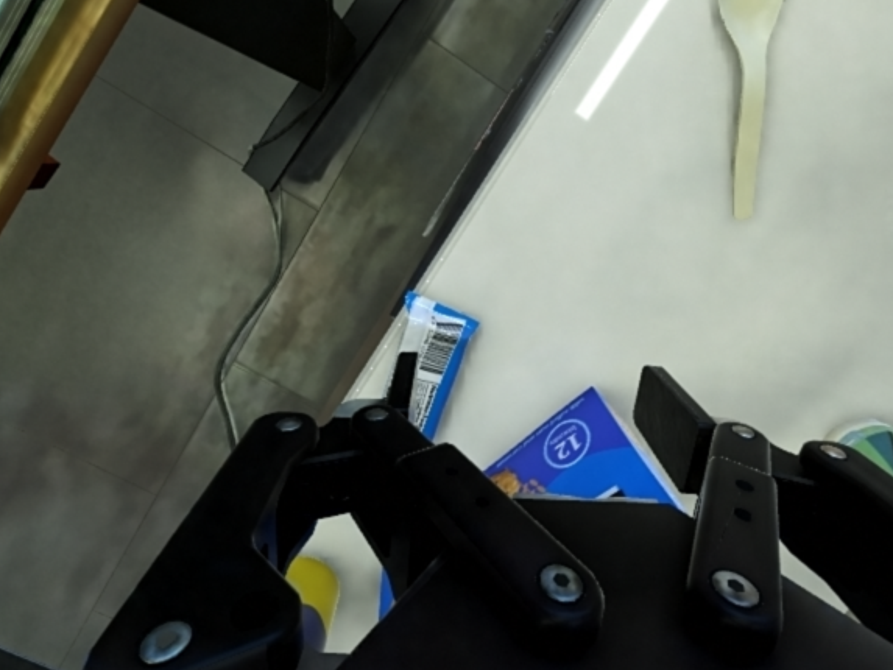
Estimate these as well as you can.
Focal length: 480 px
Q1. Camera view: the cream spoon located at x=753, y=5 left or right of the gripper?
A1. right

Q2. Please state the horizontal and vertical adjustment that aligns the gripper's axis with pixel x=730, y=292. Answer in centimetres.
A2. right: 15.6, down: 1.4

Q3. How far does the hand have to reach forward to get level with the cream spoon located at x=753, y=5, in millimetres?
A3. 143

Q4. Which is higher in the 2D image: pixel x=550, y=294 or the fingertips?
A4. pixel x=550, y=294

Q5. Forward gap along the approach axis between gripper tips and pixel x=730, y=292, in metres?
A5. 0.142

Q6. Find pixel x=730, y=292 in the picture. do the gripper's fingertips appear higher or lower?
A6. lower

